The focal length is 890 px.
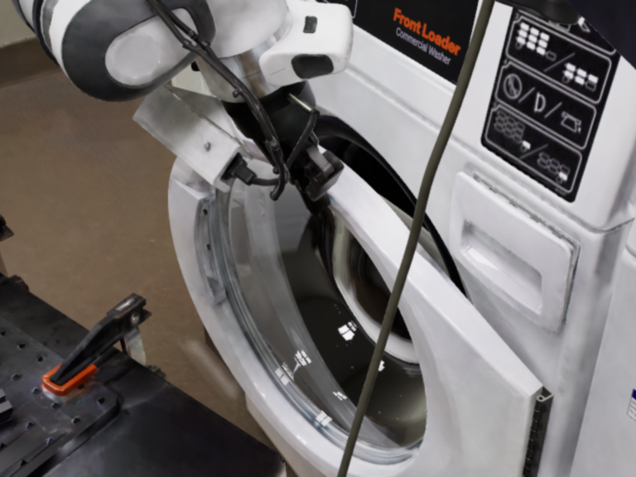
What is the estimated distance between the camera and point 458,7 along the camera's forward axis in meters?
0.741

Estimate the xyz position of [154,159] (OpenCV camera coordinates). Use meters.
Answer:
(-0.442, -0.214, 2.410)

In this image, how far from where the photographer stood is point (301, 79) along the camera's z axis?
2.334 feet

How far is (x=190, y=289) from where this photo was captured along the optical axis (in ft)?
4.099

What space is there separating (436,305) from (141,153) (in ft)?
5.738

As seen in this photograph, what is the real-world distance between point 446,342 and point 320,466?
0.403m

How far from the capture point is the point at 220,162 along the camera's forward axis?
685 millimetres

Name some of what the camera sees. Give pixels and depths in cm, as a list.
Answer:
- washer detergent drawer [502,242]: 74.6 cm

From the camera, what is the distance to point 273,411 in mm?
1206

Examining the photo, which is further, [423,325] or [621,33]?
[423,325]

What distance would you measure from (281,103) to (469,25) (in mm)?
168

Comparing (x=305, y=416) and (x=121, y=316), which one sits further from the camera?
(x=305, y=416)

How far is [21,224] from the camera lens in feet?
7.177

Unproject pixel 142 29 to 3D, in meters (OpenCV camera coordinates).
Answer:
(-0.121, -0.145, 0.617)

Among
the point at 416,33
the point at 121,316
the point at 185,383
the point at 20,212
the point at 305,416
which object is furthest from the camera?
the point at 20,212

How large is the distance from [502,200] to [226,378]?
1.122m

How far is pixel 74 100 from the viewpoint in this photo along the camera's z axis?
8.802 ft

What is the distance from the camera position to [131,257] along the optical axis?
6.801 ft
